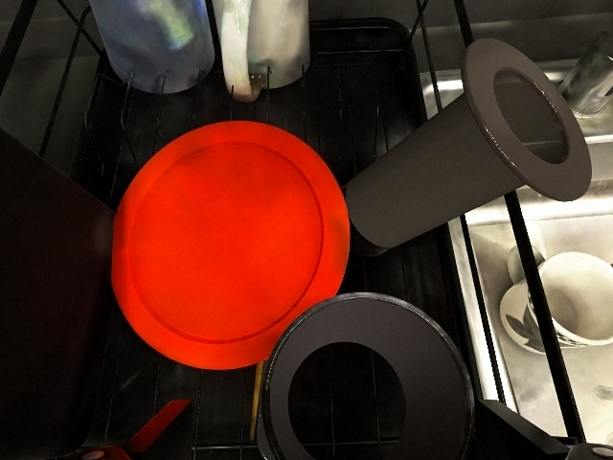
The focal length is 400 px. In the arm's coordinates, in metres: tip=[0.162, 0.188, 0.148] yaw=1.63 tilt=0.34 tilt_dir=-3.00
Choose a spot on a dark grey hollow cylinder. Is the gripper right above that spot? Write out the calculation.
Dark grey hollow cylinder: pixel (429, 402)
Going straight down, the gripper lands at: (325, 417)
Error right in the picture ≈ 0.041 m
Error up in the picture ≈ 0.006 m
Picture right, in the arm's axes = (cos(yaw), sin(yaw)) = (cos(1.63), sin(1.63)) = (-0.059, 0.998)
Picture up, in the arm's axes = (-sin(yaw), cos(yaw)) = (-0.998, -0.059)
Move = error right · picture right + error up · picture up = 0.041 · (-0.059, 0.998) + 0.006 · (-0.998, -0.059) = (-0.008, 0.041) m
Target = tip + move = (0.162, 0.188) + (-0.008, 0.041) = (0.154, 0.229) m
Distance to move = √((-0.008)² + 0.041²) = 0.042 m
Lined up (within 0.02 m)? 0.042 ≥ 0.02, so no
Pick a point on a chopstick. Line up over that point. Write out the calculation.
Chopstick: pixel (255, 410)
Going straight down, the gripper lands at: (325, 417)
Error right in the picture ≈ -0.044 m
Error up in the picture ≈ 0.004 m
Picture right, in the arm's axes = (cos(yaw), sin(yaw)) = (cos(1.63), sin(1.63)) = (-0.059, 0.998)
Picture up, in the arm's axes = (-sin(yaw), cos(yaw)) = (-0.998, -0.059)
Move = error right · picture right + error up · picture up = -0.044 · (-0.059, 0.998) + 0.004 · (-0.998, -0.059) = (-0.001, -0.044) m
Target = tip + move = (0.162, 0.188) + (-0.001, -0.044) = (0.161, 0.144) m
Distance to move = √((-0.001)² + (-0.044)²) = 0.044 m
Already lined up (within 0.02 m)? 0.044 ≥ 0.02, so no
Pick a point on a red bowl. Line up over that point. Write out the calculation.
Red bowl: pixel (261, 262)
Going straight down, the gripper lands at: (325, 417)
Error right in the picture ≈ -0.037 m
Error up in the picture ≈ 0.085 m
Picture right, in the arm's axes = (cos(yaw), sin(yaw)) = (cos(1.63), sin(1.63)) = (-0.059, 0.998)
Picture up, in the arm's axes = (-sin(yaw), cos(yaw)) = (-0.998, -0.059)
Move = error right · picture right + error up · picture up = -0.037 · (-0.059, 0.998) + 0.085 · (-0.998, -0.059) = (-0.083, -0.042) m
Target = tip + move = (0.162, 0.188) + (-0.083, -0.042) = (0.079, 0.146) m
Distance to move = √((-0.083)² + (-0.042)²) = 0.093 m
Already lined up (within 0.02 m)? 0.093 ≥ 0.02, so no
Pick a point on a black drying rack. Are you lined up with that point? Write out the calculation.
Black drying rack: pixel (565, 386)
Going straight down, the gripper lands at: (325, 417)
Error right in the picture ≈ 0.098 m
Error up in the picture ≈ 0.011 m
Picture right, in the arm's axes = (cos(yaw), sin(yaw)) = (cos(1.63), sin(1.63)) = (-0.059, 0.998)
Picture up, in the arm's axes = (-sin(yaw), cos(yaw)) = (-0.998, -0.059)
Move = error right · picture right + error up · picture up = 0.098 · (-0.059, 0.998) + 0.011 · (-0.998, -0.059) = (-0.017, 0.097) m
Target = tip + move = (0.162, 0.188) + (-0.017, 0.097) = (0.145, 0.285) m
Distance to move = √((-0.017)² + 0.097²) = 0.098 m
Lined up (within 0.02 m)? 0.098 ≥ 0.02, so no
